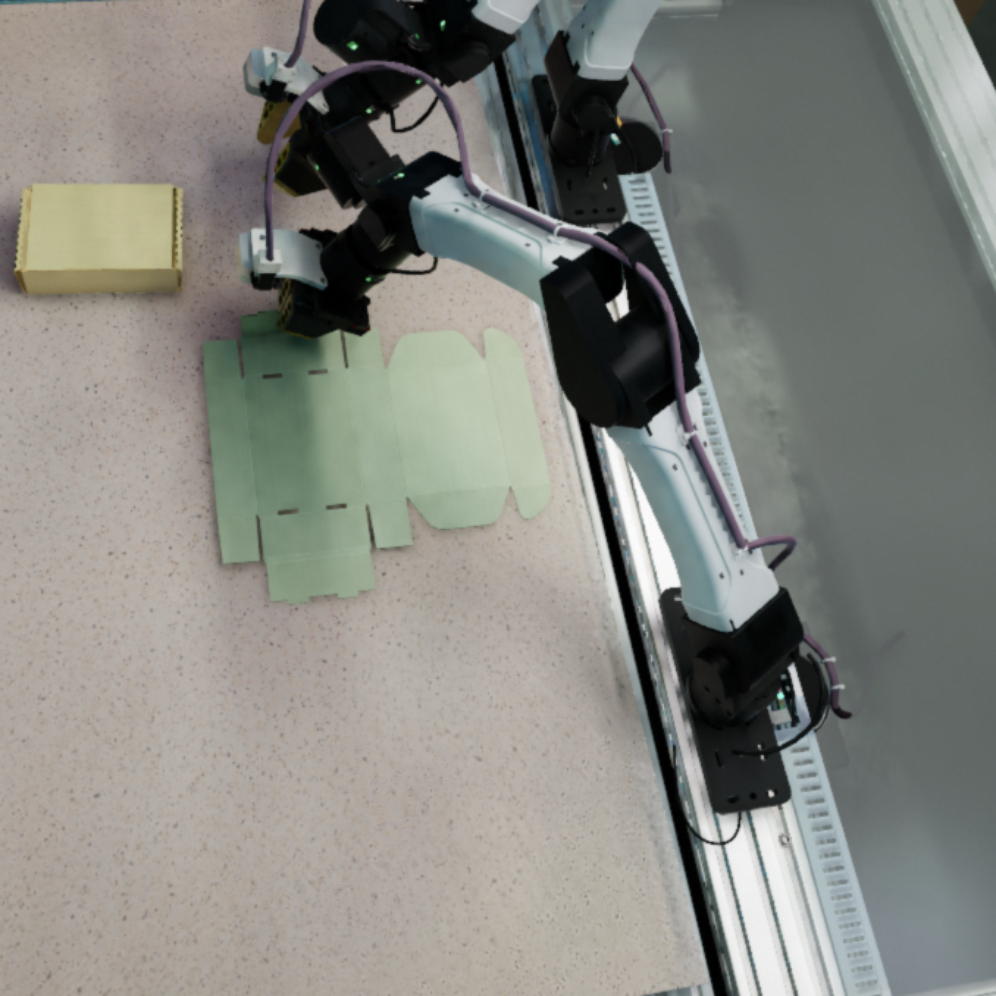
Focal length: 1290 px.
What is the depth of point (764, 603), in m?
1.022
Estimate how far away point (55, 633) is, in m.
1.116
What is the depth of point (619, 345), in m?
0.927
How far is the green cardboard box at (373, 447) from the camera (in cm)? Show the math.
Physical size ≈ 31.6 cm
Endpoints: (213, 465), (539, 429)
Size in pixels = √((539 − 213)² + (465 − 429)²) = 328 px
Depth = focal length × physical size ÷ size in pixels = 1290 × 31.6 ÷ 328 = 124.3 cm
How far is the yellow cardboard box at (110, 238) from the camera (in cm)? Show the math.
Physical size ≈ 15.6 cm
Endpoints: (17, 238), (182, 238)
Size in pixels = 182 − 17 = 165 px
Depth = focal length × physical size ÷ size in pixels = 1290 × 15.6 ÷ 165 = 122.0 cm
